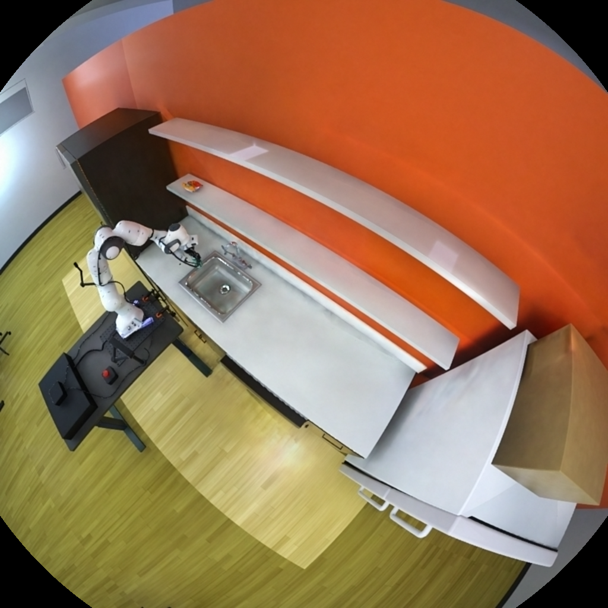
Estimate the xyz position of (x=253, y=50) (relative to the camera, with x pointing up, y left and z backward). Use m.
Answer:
(0.905, 0.179, -0.575)

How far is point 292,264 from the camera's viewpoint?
113.9 centimetres

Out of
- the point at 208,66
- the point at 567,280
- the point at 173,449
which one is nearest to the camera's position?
the point at 567,280

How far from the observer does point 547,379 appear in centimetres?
47.0

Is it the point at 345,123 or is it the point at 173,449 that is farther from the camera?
the point at 173,449

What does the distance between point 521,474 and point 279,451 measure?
187.9 cm

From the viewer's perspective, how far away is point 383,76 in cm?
47.2

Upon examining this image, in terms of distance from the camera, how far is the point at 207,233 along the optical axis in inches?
73.36

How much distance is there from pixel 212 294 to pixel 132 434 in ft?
5.170

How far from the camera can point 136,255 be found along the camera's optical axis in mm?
1712

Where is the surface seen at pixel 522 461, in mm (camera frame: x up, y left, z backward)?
(-394, -547, -384)

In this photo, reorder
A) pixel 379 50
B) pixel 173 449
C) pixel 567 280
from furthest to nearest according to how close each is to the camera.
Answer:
pixel 173 449 → pixel 567 280 → pixel 379 50

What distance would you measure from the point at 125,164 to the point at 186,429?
2.143 m

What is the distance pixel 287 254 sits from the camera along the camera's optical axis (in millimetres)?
1150

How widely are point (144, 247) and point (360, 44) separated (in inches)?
77.53

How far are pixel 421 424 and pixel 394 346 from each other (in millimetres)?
479

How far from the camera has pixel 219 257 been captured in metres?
1.747

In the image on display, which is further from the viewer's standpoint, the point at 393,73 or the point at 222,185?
the point at 222,185

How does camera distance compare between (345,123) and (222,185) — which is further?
(222,185)

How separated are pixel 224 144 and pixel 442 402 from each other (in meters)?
1.529

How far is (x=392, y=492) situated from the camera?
835mm

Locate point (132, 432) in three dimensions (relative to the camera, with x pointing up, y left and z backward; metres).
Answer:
(-1.186, 1.586, -1.773)

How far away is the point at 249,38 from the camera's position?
539 mm
